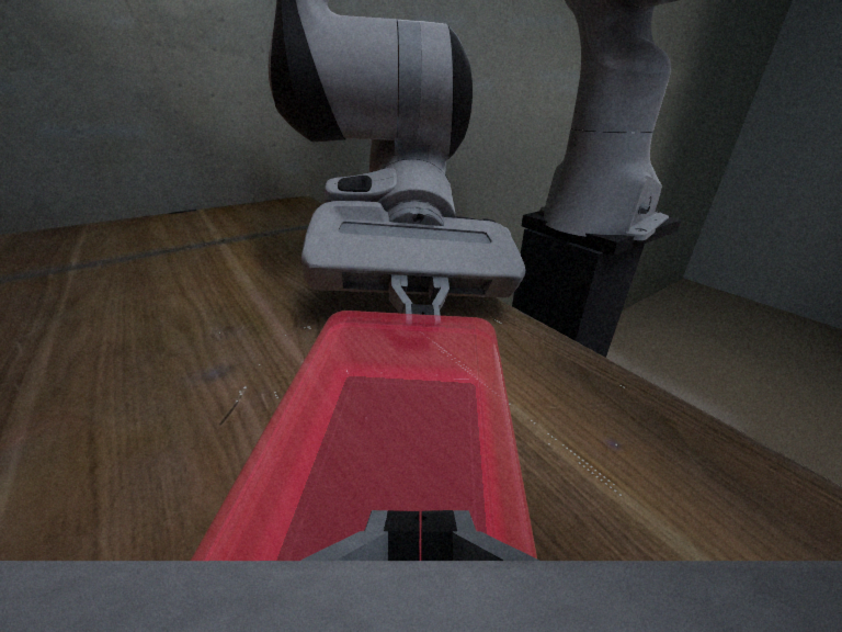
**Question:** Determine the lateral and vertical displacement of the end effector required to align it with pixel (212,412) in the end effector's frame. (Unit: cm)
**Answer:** Adjust 15 cm to the left and 2 cm up.

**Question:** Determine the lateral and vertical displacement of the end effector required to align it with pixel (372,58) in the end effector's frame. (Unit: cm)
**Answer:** Adjust 4 cm to the left and 30 cm up.

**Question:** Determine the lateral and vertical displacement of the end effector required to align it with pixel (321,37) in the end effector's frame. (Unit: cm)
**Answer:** Adjust 8 cm to the left and 31 cm up.

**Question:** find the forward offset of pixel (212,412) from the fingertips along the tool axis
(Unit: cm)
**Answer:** 14 cm more.

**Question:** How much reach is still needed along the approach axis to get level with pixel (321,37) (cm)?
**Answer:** 14 cm more.

